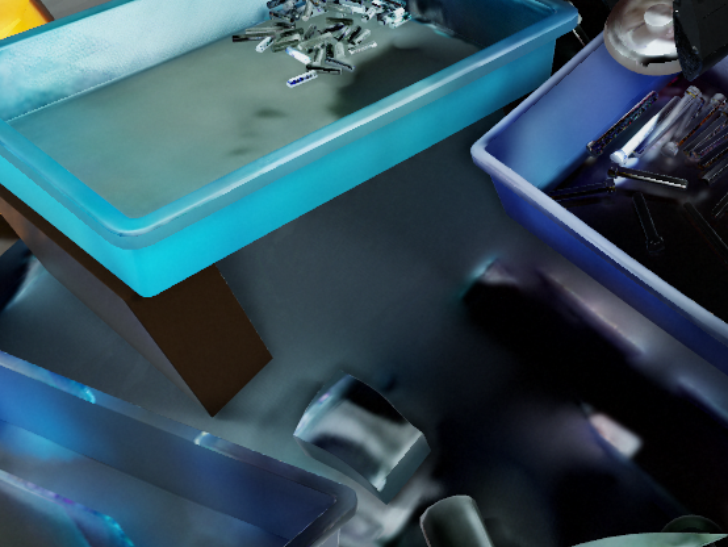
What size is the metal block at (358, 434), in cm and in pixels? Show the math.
Physical size: about 7.7 cm
Endpoints: (310, 402), (414, 471)
Apparent size = sqrt((414 - 310)^2 + (471 - 402)^2) = 125 px
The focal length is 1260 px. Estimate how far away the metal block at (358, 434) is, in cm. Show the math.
Depth = focal length * physical size / apparent size = 1260 * 7.7 / 125 = 77.6 cm
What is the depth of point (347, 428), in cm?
76.3
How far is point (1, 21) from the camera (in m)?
1.25
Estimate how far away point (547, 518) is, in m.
0.73
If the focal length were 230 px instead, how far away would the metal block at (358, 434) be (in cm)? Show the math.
Depth = focal length * physical size / apparent size = 230 * 7.7 / 125 = 14.2 cm
